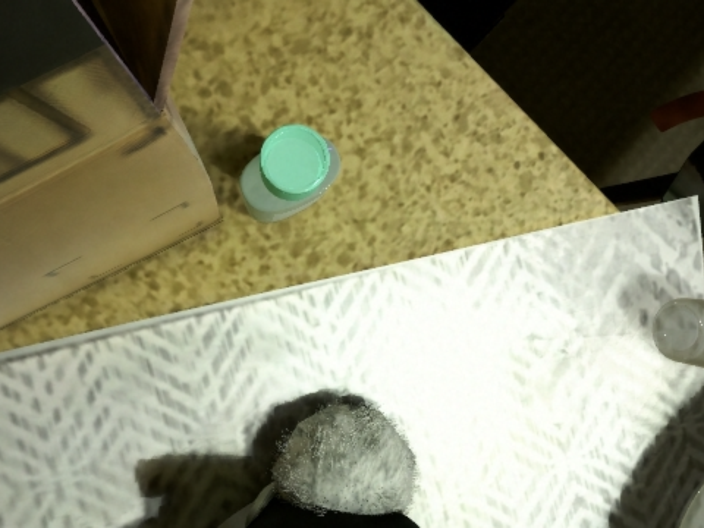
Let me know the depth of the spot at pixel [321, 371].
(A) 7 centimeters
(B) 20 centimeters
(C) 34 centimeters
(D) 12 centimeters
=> C
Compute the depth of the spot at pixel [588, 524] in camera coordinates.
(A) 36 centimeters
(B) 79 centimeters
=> A
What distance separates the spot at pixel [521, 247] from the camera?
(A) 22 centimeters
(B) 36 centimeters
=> B
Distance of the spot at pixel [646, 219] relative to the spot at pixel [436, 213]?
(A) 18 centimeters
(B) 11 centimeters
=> B
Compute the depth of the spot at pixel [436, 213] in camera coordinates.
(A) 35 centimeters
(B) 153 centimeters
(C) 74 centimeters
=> A
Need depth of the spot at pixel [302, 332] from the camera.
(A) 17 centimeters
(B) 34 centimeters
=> B
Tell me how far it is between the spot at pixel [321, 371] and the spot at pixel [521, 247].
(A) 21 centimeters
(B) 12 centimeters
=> B
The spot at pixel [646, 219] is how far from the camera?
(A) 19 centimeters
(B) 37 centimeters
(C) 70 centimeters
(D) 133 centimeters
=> B
